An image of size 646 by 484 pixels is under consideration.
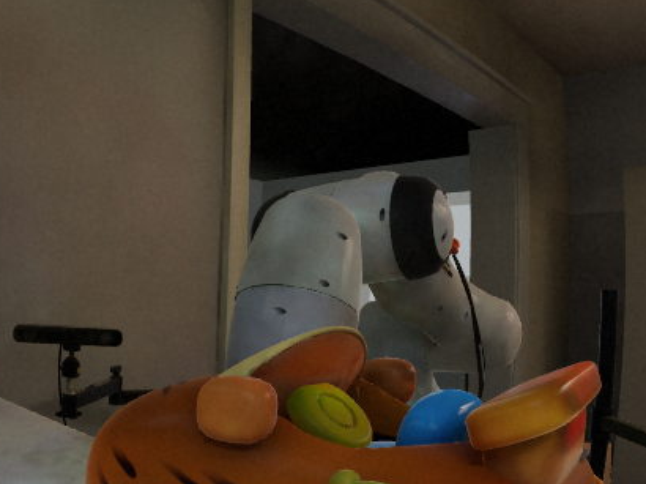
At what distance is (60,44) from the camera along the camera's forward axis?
1172 millimetres

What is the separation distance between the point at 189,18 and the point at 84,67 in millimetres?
332

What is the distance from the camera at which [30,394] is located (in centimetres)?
110.6

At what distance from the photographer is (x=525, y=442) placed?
0.098 meters

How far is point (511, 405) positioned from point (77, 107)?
1254 mm

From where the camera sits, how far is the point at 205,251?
1462 mm

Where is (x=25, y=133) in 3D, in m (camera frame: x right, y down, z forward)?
(-0.550, -0.205, 1.111)

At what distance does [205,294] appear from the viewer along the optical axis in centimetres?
145.9

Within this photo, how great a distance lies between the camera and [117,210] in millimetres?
1274

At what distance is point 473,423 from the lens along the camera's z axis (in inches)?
3.96

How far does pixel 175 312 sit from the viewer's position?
54.70 inches

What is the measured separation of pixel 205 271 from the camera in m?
1.461

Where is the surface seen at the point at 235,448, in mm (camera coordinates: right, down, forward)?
(-15, 38, 114)

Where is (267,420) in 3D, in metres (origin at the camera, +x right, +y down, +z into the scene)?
(-0.009, 0.032, 0.113)

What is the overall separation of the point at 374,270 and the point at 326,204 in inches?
4.10
